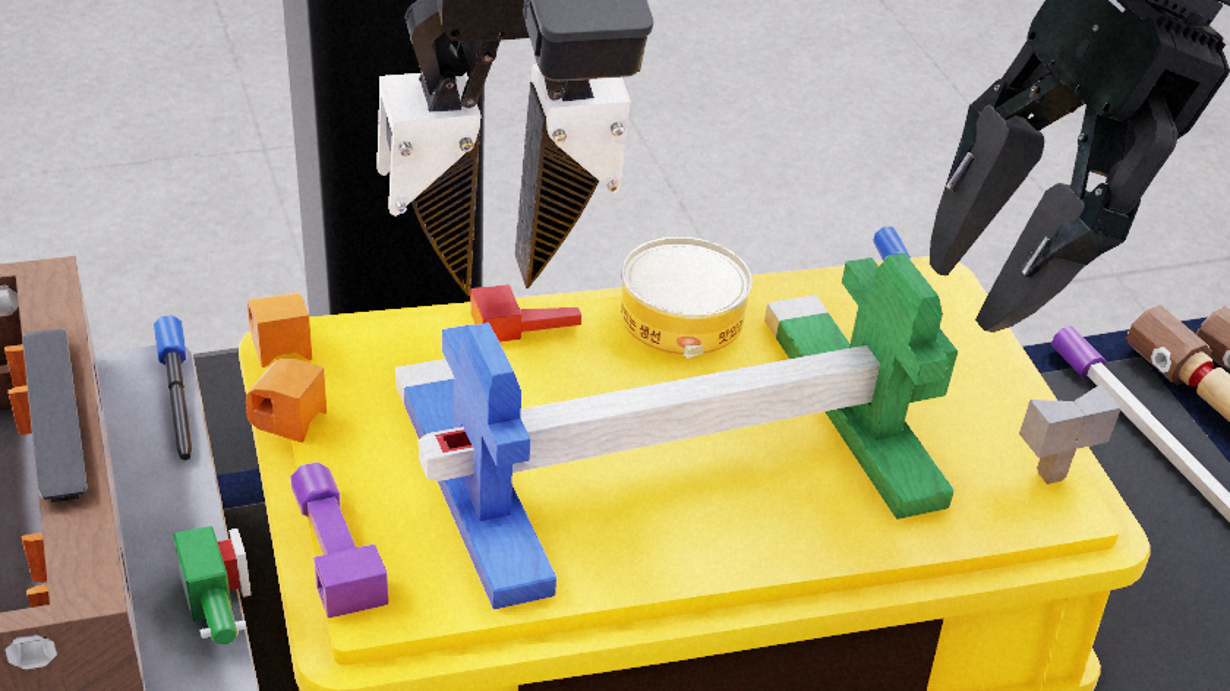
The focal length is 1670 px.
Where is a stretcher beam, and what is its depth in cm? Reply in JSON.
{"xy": [630, 413], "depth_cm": 82.7}
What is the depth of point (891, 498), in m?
0.87
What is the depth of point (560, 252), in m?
2.50
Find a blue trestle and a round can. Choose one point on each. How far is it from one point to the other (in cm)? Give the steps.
Blue trestle: pixel (470, 384), depth ≈ 78.1 cm
Round can: pixel (684, 280), depth ≈ 95.2 cm
Difference in the image plane ≈ 13.1 cm
Depth difference = 95.2 - 78.1 = 17.1 cm
Total distance = √(difference in the image plane² + depth difference²) = √(13.1² + 17.1²) = 21.5 cm
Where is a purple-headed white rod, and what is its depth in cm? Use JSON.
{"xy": [1075, 343], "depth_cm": 115.2}
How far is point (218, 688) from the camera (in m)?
0.75
